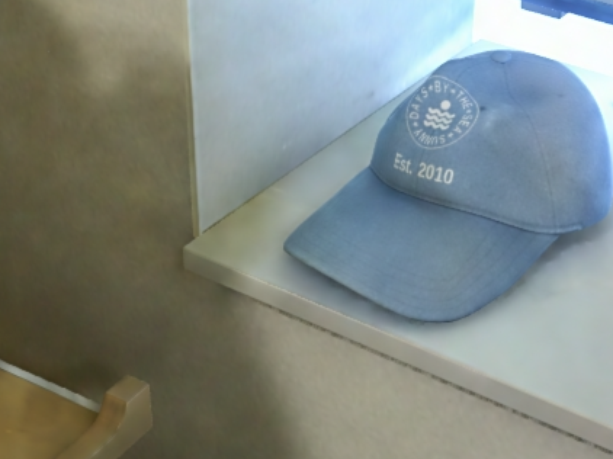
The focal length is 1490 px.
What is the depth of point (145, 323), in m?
1.08
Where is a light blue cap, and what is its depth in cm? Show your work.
Location: (477, 205)
Opposite edges: (387, 119), (532, 264)
Apparent size = √((532 - 387)² + (264 - 119)²) = 205 px
Real size ≈ 13.9 cm
Depth = focal length · real size / apparent size = 1490 · 13.9 / 205 = 101.0 cm
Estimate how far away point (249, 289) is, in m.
0.97
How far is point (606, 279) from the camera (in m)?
0.96
